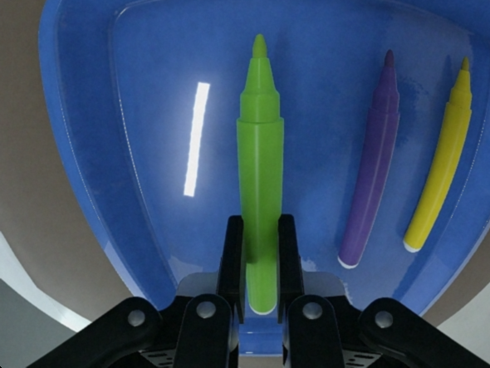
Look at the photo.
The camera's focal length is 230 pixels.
Which way to the yellow pen near [432, 194] from the tool tip, left or right?
Right
pointing at the purple pen near [384, 95]: required horizontal and vertical move
Right 51 mm; up 56 mm
Would the hand remain short of the yellow pen near [432, 194] following a 30 mm forward move along its axis? Answer yes or no.
No
how far ahead along the gripper direction is the purple pen near [384, 95]
17 mm
